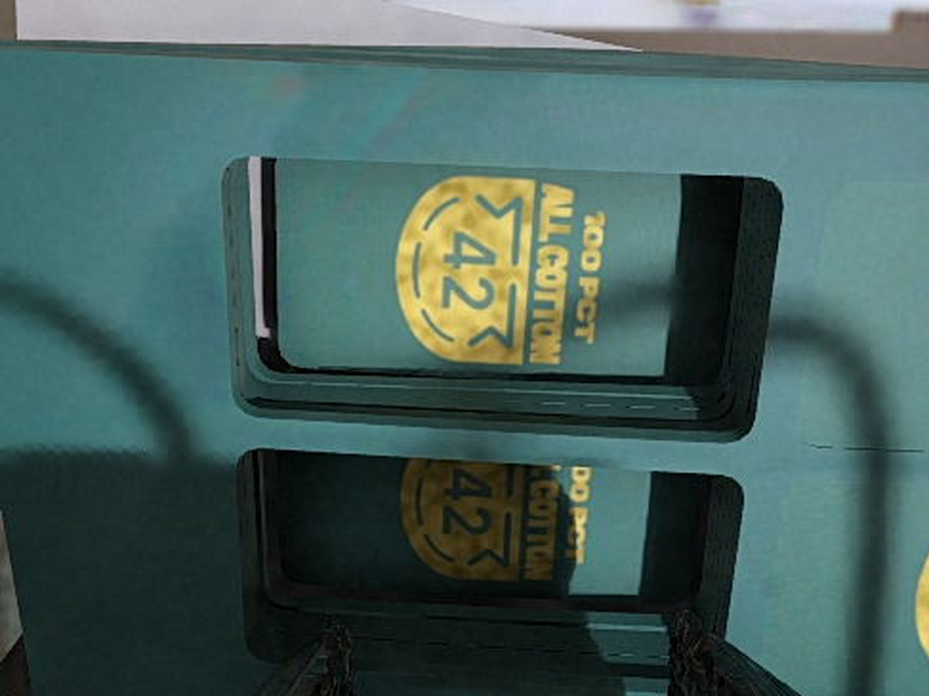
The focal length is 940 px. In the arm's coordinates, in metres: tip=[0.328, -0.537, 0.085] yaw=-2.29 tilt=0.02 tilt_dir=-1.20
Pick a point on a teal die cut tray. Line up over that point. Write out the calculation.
Teal die cut tray: at (100, 246)
Spot straight below the gripper: (507, 516)
Error right in the picture ≈ -0.061 m
Error up in the picture ≈ 0.057 m
Picture right, in the arm's axes = (cos(yaw), sin(yaw)) = (cos(-2.29), sin(-2.29)) = (-0.659, -0.752)
Picture up, in the arm's axes = (-sin(yaw), cos(yaw)) = (0.752, -0.659)
Move = error right * picture right + error up * picture up = -0.061 * (-0.659, -0.752) + 0.057 * (0.752, -0.659) = (0.083, 0.008) m
Target = tip + move = (0.328, -0.537) + (0.083, 0.008) = (0.411, -0.529) m
Length of the move = sqrt(0.083^2 + 0.008^2) = 0.083 m
Lined up to begin with (within 0.02 m)? 0.083 >= 0.02, so no
